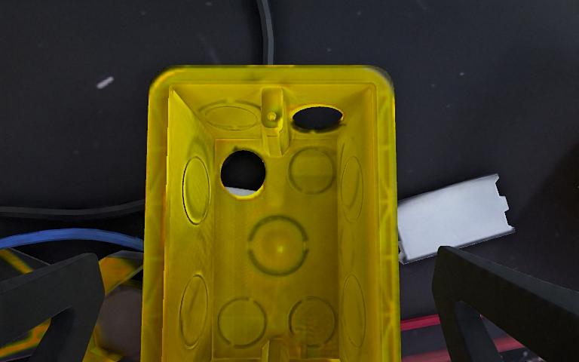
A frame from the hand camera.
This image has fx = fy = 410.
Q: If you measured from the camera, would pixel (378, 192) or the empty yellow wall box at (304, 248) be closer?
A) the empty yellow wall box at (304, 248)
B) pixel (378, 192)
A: B
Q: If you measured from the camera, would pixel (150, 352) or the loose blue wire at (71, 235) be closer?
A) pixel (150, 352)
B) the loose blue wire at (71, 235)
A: A
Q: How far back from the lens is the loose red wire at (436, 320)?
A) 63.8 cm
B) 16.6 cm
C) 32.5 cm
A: B
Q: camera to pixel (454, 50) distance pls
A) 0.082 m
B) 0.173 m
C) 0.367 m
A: B
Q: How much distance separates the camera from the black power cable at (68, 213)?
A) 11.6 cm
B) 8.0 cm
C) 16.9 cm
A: C
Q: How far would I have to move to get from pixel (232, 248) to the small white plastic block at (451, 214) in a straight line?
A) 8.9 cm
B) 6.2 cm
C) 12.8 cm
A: A
